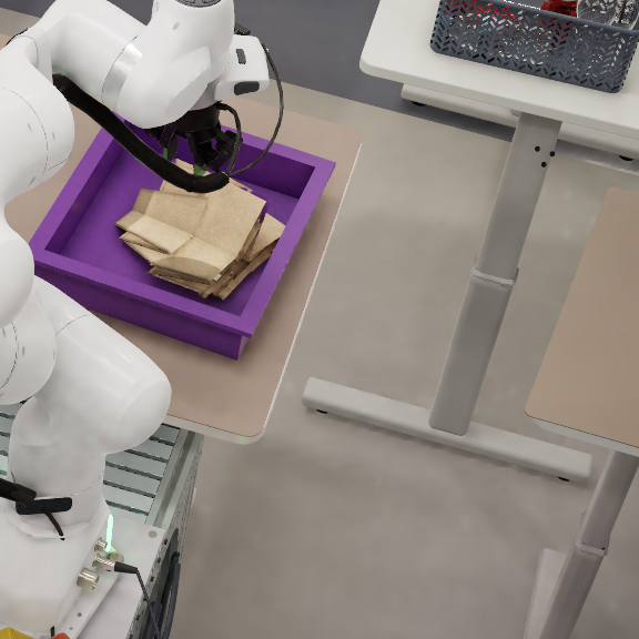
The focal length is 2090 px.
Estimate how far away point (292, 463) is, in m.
3.611
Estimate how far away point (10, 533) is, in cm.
238.2
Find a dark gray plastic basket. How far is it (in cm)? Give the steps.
Location: (564, 56)
Endpoints: (432, 29), (633, 57)
Apparent span = √((633 − 432)² + (57 − 29)²) = 203 px
True span ≈ 28.9 cm
Depth = focal length × true span ÷ apparent span = 2090 × 28.9 ÷ 203 = 297.5 cm
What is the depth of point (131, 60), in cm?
220.0
